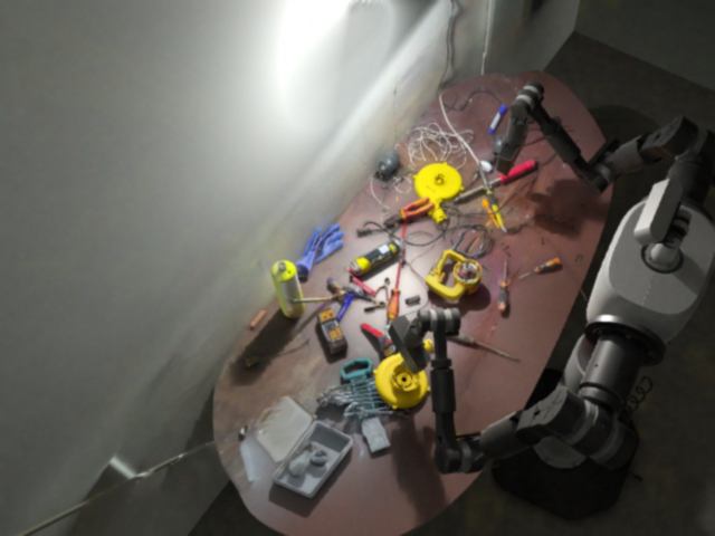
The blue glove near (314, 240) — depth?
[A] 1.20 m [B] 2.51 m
B
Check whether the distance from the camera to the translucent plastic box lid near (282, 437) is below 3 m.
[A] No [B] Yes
B
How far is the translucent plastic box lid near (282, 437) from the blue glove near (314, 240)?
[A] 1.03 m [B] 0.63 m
B
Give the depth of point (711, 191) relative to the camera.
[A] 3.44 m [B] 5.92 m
A
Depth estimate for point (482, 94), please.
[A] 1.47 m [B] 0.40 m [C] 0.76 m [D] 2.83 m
D
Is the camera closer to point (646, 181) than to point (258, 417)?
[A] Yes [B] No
B
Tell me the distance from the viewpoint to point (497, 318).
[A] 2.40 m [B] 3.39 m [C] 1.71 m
A
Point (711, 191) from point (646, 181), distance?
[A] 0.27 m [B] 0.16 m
A
